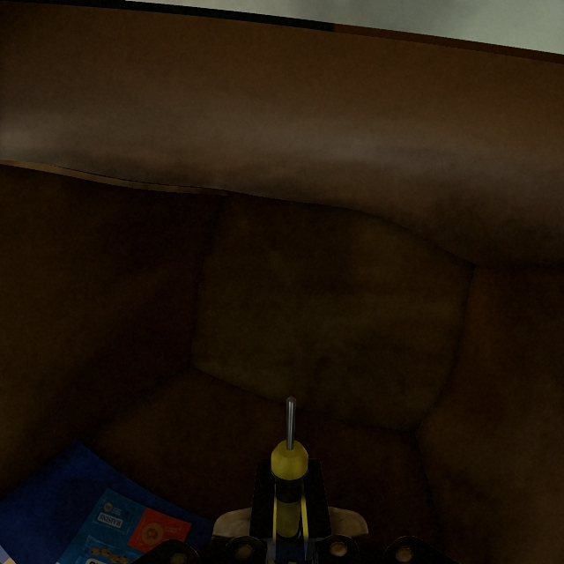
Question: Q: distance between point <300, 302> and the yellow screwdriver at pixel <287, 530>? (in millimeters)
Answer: ~163 millimeters.

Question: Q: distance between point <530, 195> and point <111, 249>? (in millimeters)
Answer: ~181 millimeters.

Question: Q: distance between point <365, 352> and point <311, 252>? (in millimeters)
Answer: ~92 millimeters.

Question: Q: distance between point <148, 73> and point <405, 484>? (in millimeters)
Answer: ~240 millimeters.

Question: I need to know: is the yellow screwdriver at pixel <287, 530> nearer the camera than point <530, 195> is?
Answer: No.

